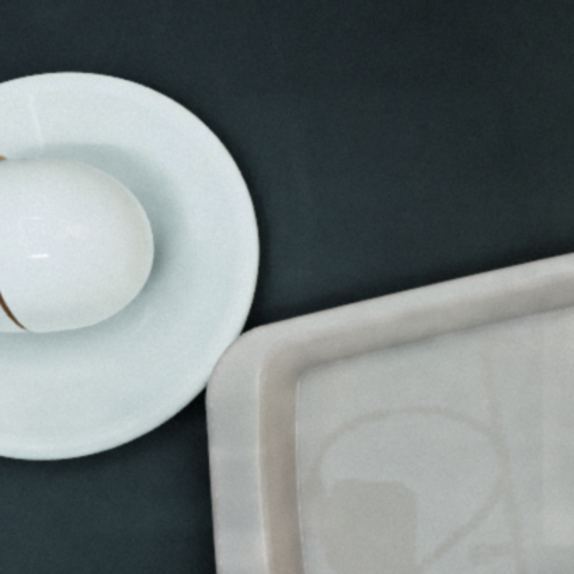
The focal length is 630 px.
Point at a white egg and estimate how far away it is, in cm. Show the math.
Position in the image: (42, 208)
Edge pixels: (63, 158), (74, 328)
Size in pixels = √((74 - 63)² + (328 - 158)²) = 170 px
Physical size ≈ 3.6 cm
Distance from the camera = focal length × physical size / size in pixels = 630 × 3.6 / 170 = 13.3 cm
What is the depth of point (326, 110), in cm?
17.3
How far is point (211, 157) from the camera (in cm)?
16.1
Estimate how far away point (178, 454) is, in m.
0.157
